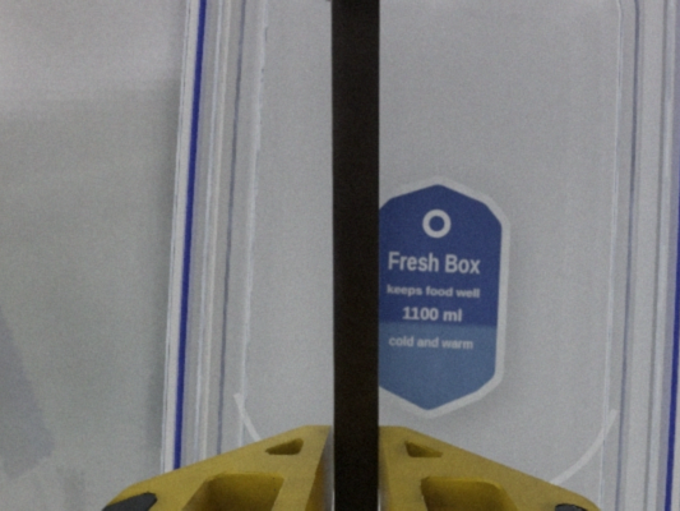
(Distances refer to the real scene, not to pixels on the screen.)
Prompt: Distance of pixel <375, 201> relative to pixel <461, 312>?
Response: 1.9 inches

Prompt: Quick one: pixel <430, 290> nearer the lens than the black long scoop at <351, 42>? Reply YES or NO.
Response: NO

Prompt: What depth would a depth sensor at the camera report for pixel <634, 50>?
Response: 4.7 inches

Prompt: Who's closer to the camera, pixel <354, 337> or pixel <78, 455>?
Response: pixel <354, 337>

